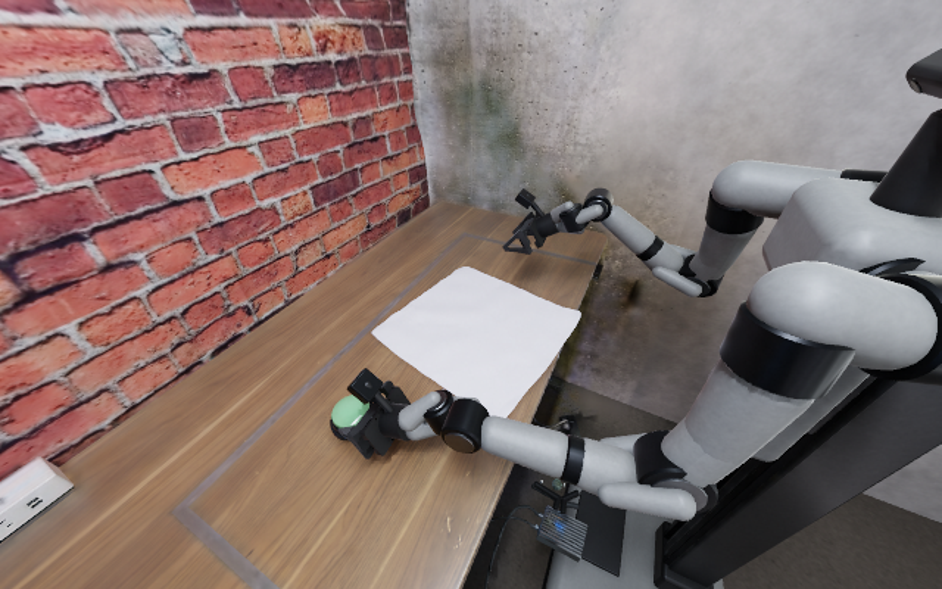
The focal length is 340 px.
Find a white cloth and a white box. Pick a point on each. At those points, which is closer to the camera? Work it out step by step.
White cloth: pixel (493, 342), depth ≈ 84.7 cm
White box: pixel (37, 496), depth ≈ 55.6 cm
Compare the depths: 55.6 < 84.7
Answer: white box
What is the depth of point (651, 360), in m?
1.484
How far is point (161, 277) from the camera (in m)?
0.693
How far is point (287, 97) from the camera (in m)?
0.822
